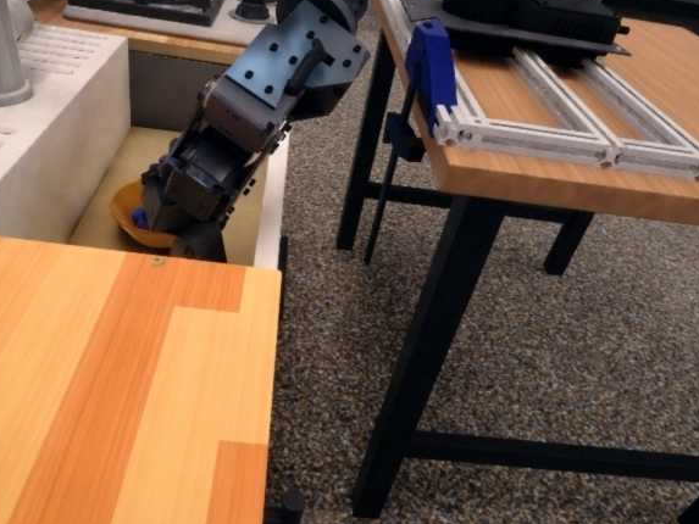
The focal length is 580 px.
What is the distance between the camera and the stove knob seen at (258, 10)?
Options: 148.3 centimetres | 59.0 centimetres | 235.2 centimetres | 93.5 centimetres
=> 59.0 centimetres
Compute the depth of the spot at (354, 289) in camera coordinates.
Options: 179.6 centimetres | 46.0 centimetres | 72.5 centimetres | 114.1 centimetres
=> 114.1 centimetres
In this picture, how far from the camera is the spot at (189, 28)?
Options: 54.7 centimetres | 26.2 centimetres | 114.1 centimetres | 12.5 centimetres
=> 54.7 centimetres
